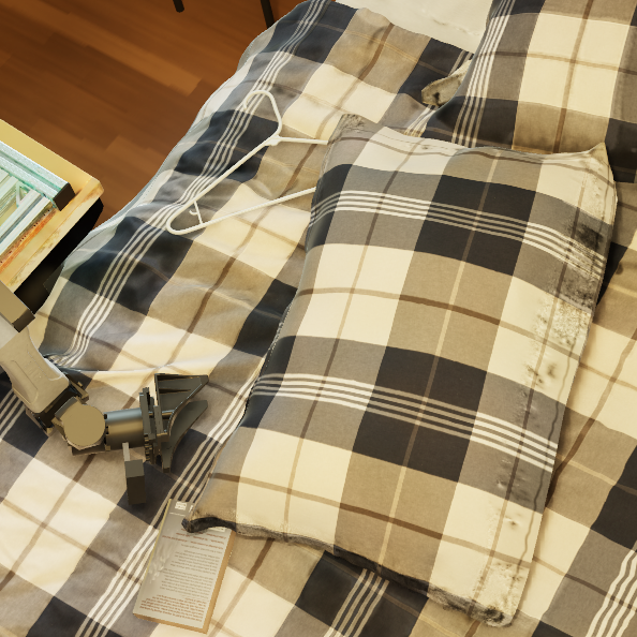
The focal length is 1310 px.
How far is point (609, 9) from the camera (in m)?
2.15
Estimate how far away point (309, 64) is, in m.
2.34
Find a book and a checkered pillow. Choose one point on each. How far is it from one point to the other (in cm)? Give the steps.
Book: at (171, 578), depth ~ 186.2 cm
Checkered pillow: at (345, 426), depth ~ 182.7 cm
Gap in the image plane ~ 33.3 cm
Depth gap = 186.2 - 182.7 = 3.5 cm
Distance = sqrt(gap in the image plane**2 + depth gap**2) = sqrt(33.3**2 + 3.5**2) = 33.5 cm
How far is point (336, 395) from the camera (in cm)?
185.3
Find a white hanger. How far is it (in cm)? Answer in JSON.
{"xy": [273, 142], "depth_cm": 225.0}
